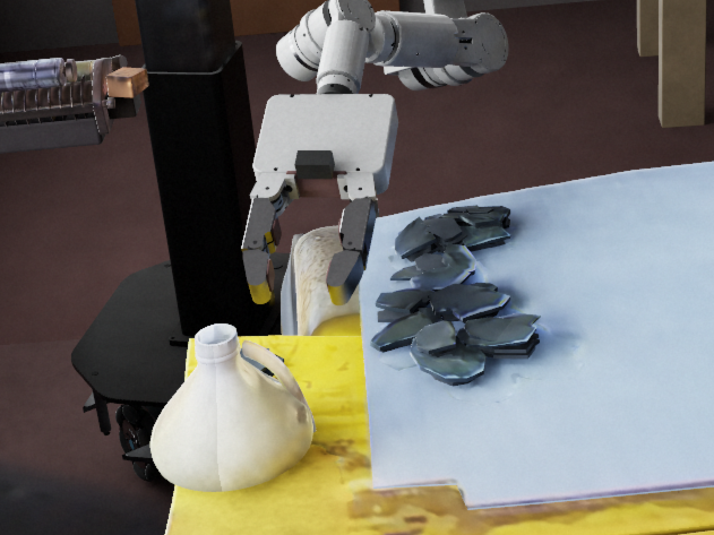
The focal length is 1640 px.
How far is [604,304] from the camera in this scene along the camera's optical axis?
182.0 cm

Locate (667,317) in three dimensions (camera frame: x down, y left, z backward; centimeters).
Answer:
(5.4, -33.6, -179.4)

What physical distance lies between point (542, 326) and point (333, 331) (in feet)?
0.78

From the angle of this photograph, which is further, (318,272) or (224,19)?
(224,19)

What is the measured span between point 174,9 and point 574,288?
1029 millimetres

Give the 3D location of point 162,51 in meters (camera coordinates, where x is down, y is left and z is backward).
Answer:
(-0.351, 0.316, -2.654)

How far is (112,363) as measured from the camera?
2888 millimetres

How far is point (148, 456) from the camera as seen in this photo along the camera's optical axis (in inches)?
111.91

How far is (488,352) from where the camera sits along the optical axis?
1751 mm

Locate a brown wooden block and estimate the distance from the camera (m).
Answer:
(122, 83), 2.089 m

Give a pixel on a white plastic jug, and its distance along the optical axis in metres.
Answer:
(230, 404), 1.584 metres

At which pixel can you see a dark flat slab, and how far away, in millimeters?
(399, 301), 1845 millimeters

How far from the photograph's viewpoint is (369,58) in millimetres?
2148

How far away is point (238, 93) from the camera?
8.988 feet

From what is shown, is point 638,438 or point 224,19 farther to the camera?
point 224,19

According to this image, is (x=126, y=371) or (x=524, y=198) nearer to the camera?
(x=524, y=198)

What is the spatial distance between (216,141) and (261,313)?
0.37 meters

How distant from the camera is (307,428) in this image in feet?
5.34

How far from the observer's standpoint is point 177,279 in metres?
2.87

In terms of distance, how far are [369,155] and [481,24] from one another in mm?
515
